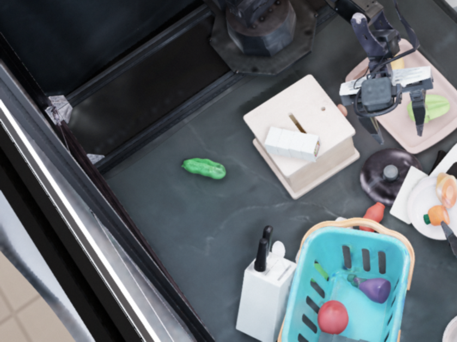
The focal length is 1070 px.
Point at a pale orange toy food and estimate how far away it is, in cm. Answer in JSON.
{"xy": [445, 191], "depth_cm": 185.0}
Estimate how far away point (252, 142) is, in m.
2.028
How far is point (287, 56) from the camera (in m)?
2.070
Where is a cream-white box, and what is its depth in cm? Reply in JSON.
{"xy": [294, 101], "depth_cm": 192.7}
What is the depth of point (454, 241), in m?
1.582
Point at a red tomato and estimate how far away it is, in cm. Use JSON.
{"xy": [329, 319], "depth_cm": 179.9}
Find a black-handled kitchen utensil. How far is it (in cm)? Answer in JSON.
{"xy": [263, 245], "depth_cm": 173.7}
